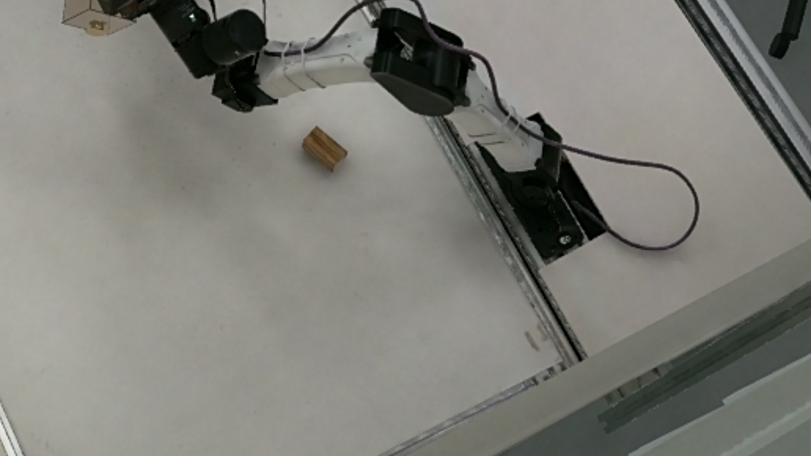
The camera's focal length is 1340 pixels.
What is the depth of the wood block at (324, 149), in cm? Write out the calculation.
True size: about 6.1 cm
Edges: (308, 135), (340, 163)
Size in pixels = sqrt((340 - 308)^2 + (163 - 135)^2) = 43 px
Distance = focal length * true size / size in pixels = 1340 * 6.1 / 43 = 190.1 cm
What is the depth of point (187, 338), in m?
1.773
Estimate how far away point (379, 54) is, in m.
1.586
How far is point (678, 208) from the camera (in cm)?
196.3
